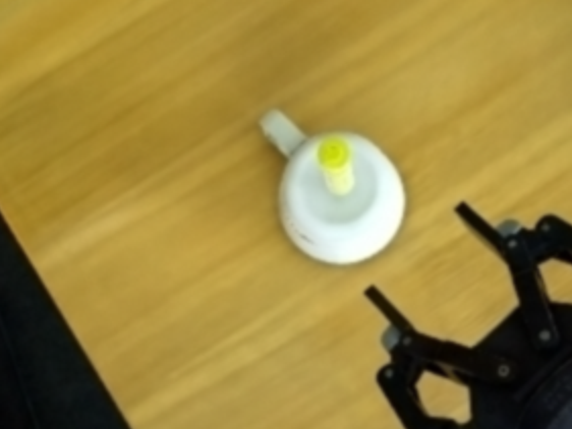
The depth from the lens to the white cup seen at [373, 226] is 28.0 inches.
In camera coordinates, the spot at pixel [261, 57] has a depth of 32.1 inches.
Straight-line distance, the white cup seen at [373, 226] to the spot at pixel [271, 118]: 4.3 inches.
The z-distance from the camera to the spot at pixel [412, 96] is 31.6 inches.
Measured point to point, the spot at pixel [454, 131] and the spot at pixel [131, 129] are 9.9 inches apart.
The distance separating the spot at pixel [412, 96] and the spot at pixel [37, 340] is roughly 36.3 inches.
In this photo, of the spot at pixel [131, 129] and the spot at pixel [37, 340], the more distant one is the spot at pixel [37, 340].
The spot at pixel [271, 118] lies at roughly 29.4 inches from the camera.
